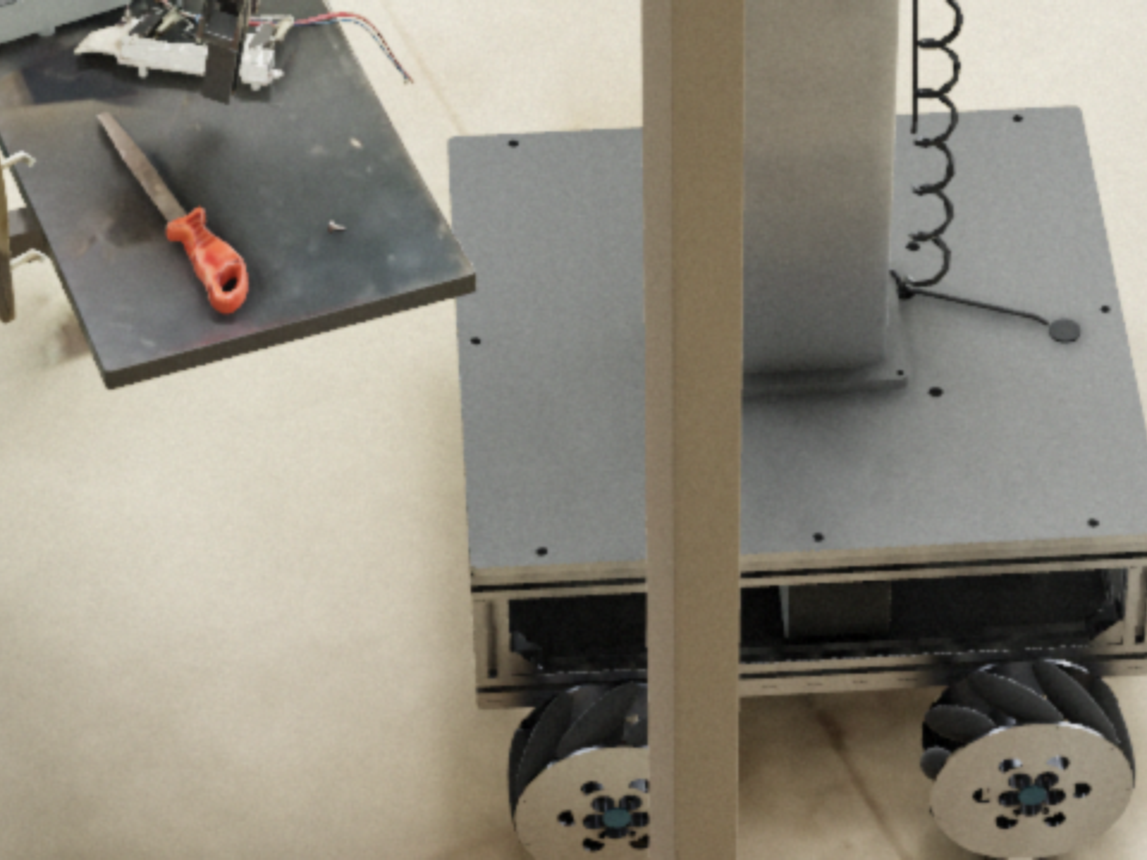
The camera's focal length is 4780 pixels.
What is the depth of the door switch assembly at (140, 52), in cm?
384.0
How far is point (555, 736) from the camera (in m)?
4.038
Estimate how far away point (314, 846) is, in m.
4.166
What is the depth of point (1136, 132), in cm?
482.5
